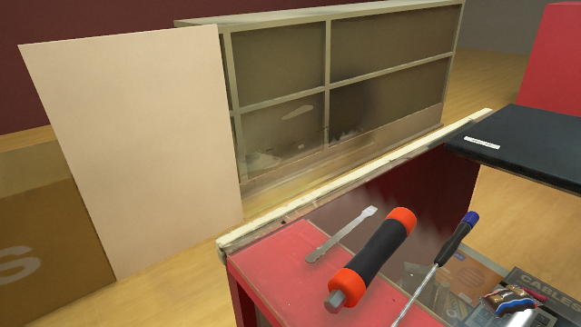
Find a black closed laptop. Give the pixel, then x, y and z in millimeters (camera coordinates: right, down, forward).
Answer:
(510, 131), at (341, -50, 500)

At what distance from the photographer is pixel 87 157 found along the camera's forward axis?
3.833 ft

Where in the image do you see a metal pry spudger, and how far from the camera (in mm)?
(370, 212), 385 mm

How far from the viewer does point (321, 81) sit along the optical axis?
5.863 ft

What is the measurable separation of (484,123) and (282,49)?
3.907ft

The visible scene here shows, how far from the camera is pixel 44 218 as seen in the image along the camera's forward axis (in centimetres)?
115.7

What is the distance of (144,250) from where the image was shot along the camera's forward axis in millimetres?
1448

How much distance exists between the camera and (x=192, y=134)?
1.39m

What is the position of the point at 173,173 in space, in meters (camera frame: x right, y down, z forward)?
(-0.505, 0.041, 1.398)

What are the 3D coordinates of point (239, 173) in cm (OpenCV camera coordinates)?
(-26.5, 5.4, 167.0)

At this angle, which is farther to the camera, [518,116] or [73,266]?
[73,266]

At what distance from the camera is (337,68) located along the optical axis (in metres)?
1.82

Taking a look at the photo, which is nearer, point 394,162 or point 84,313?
point 394,162

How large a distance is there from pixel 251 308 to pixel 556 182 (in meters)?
0.40

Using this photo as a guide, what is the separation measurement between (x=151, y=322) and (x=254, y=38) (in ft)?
4.09

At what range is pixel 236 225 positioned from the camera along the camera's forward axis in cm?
172.6

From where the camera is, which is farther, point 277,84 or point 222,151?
point 277,84

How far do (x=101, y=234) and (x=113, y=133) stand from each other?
16.88 inches

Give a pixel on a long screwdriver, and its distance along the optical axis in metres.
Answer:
(469,216), 0.353 metres

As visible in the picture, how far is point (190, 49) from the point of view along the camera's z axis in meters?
1.25
